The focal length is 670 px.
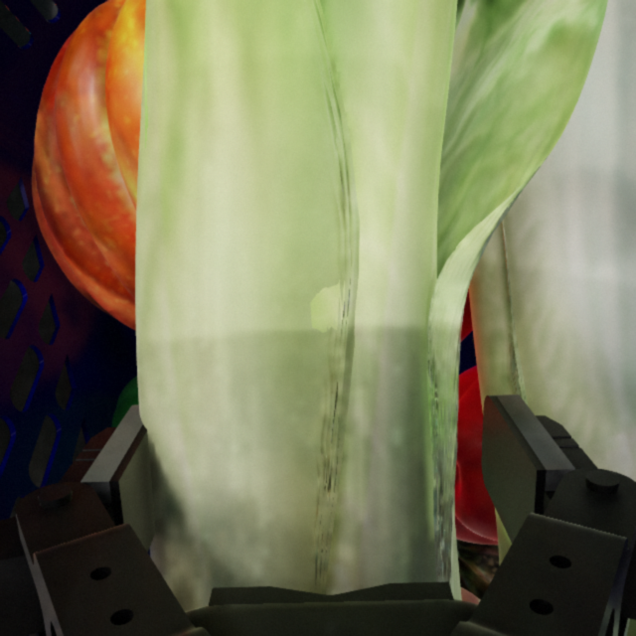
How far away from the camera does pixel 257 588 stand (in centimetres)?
8.7

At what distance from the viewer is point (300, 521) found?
110 millimetres

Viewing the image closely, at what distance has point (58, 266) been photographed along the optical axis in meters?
0.301

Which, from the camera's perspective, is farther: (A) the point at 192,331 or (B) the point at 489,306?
(B) the point at 489,306

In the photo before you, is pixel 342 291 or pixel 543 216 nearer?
pixel 342 291

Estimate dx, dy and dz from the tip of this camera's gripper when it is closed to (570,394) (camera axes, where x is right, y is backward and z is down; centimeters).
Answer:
(6.4, -2.0, -0.7)

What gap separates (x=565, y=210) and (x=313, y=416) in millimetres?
100

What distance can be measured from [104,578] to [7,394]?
0.581 feet

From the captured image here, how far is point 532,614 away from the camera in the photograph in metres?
0.071

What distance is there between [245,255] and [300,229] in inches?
0.42

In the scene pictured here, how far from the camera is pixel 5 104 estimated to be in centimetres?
29.0

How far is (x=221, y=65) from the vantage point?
10.8cm

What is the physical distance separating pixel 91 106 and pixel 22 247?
82 millimetres

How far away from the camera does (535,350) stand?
176 millimetres

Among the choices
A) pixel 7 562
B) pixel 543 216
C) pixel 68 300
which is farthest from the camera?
pixel 68 300

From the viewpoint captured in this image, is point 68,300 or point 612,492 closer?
point 612,492

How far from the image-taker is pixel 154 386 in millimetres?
127

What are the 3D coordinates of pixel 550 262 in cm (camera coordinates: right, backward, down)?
(6.0, -17.2, -1.4)

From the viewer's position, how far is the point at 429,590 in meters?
0.086

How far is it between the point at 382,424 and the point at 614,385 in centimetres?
9.1

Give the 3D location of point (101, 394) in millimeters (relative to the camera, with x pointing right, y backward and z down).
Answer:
(-98, -300, 34)

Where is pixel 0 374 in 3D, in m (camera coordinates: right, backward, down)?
(-0.112, -0.234, 0.020)

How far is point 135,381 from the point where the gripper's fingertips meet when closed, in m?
0.173

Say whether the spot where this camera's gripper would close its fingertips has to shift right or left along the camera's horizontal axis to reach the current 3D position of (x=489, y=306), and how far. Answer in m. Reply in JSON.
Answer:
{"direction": "right", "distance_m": 0.046}

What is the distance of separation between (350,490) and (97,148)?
0.167 metres

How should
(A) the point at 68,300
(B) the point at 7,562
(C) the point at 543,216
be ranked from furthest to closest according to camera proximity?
(A) the point at 68,300 → (C) the point at 543,216 → (B) the point at 7,562

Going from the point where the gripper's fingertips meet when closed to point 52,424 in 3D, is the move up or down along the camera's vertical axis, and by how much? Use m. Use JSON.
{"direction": "down", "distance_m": 0.058}
